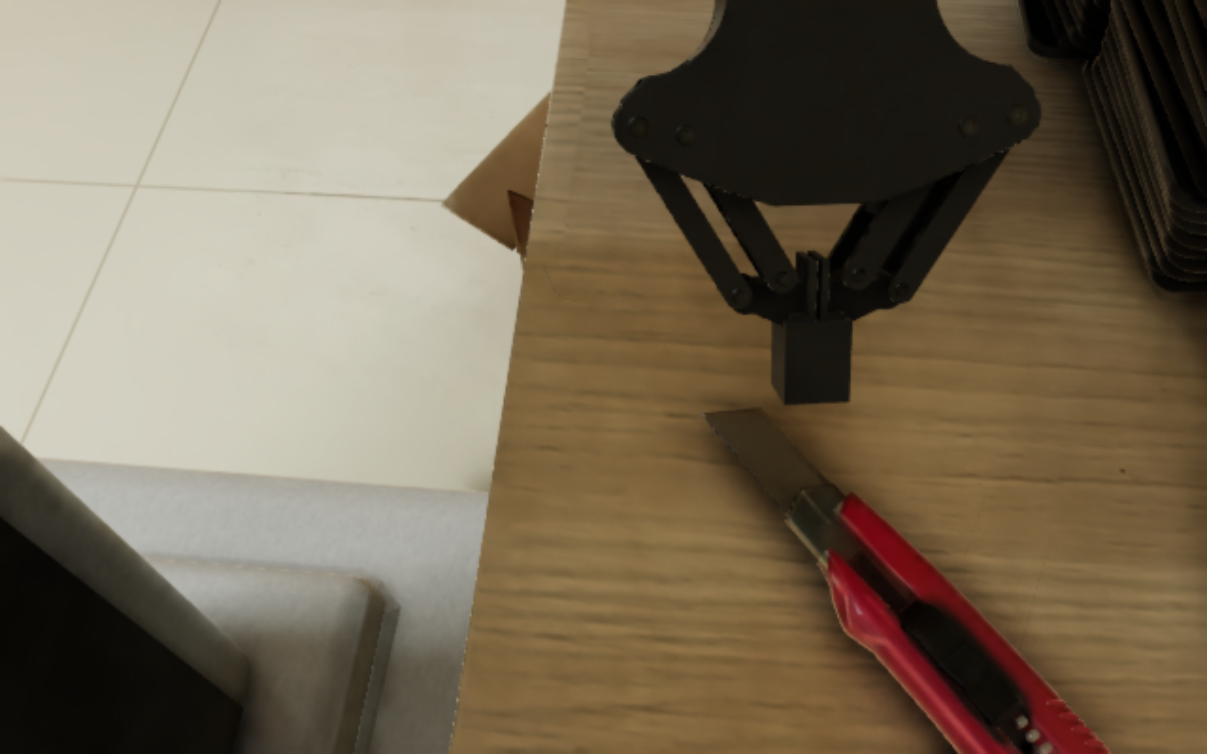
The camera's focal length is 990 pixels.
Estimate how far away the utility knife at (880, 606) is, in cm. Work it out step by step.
Actual span ≈ 2.9 cm
Edges: (850, 635), (929, 561)
Apparent span = √((929 − 850)² + (635 − 561)²) = 108 px
Distance from the camera = focal length × actual span ÷ apparent span = 990 × 2.9 ÷ 108 = 26.6 cm
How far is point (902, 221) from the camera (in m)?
0.218
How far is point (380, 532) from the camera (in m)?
0.760
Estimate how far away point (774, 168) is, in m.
0.212
